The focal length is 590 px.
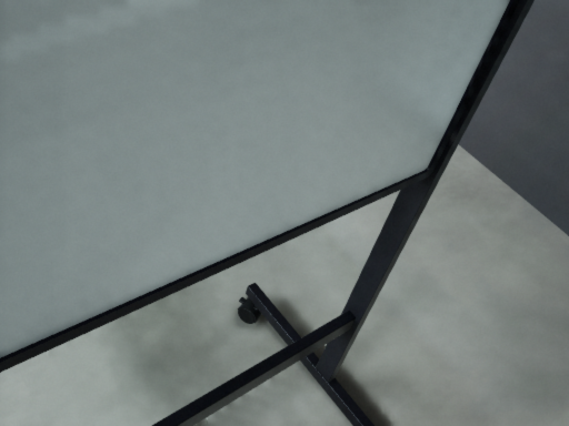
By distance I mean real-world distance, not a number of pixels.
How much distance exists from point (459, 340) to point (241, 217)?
3.579 feet

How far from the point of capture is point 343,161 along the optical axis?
2.172 feet

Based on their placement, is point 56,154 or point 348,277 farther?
point 348,277

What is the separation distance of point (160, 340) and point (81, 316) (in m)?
0.804

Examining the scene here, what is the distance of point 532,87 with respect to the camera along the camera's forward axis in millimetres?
1893

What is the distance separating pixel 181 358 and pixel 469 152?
1.357 m

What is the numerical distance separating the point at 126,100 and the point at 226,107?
9.4cm

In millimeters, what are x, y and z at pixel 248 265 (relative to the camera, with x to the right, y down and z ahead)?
(-93, 136, 1525)

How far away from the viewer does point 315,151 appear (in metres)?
0.608

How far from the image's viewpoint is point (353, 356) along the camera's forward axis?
1.403 metres

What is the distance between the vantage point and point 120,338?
128.8cm

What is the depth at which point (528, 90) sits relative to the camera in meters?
1.908

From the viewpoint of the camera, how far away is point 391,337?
1471 mm

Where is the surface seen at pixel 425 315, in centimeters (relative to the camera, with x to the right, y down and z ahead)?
(36.8, 26.9, 154.9)

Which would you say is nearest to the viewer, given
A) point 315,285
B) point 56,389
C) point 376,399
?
point 56,389

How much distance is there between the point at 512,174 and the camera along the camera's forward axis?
6.691 feet

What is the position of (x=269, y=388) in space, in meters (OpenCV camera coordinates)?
(-0.033, 0.384, 1.289)

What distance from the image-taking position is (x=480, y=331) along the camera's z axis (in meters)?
1.558

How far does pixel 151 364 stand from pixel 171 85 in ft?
3.147

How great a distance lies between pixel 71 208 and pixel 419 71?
15.52 inches

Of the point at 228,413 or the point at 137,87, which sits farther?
the point at 228,413

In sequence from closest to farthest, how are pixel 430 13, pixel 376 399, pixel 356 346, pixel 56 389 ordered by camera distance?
pixel 430 13, pixel 56 389, pixel 376 399, pixel 356 346

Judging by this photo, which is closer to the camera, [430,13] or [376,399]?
[430,13]
